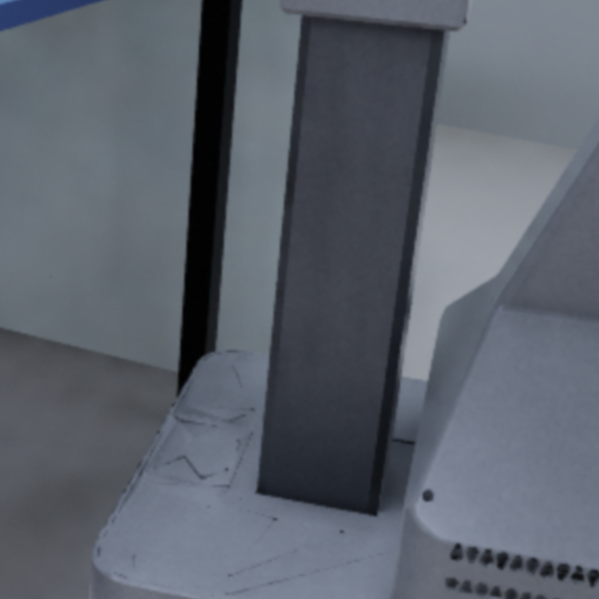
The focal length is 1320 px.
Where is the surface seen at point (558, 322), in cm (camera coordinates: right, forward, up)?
(23.1, 121.7, -2.0)

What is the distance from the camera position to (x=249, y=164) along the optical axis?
189.9 centimetres

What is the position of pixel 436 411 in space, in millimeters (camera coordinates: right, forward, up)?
(124, 1231, -103)

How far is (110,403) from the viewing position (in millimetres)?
1955

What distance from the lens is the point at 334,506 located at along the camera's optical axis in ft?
4.33

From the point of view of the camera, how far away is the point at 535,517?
3.649 ft

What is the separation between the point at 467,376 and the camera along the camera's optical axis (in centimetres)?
118.9

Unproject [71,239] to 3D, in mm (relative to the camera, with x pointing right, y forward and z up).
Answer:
(-357, 2043, 94)

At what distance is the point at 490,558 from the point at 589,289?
26.3 cm

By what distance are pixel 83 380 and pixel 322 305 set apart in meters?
0.86

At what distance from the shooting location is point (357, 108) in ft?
3.81

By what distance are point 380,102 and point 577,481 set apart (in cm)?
36.1

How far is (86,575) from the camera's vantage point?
156.2 centimetres

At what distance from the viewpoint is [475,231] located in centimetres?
278.1

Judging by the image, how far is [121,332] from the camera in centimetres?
207.5

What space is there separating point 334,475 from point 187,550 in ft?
0.56
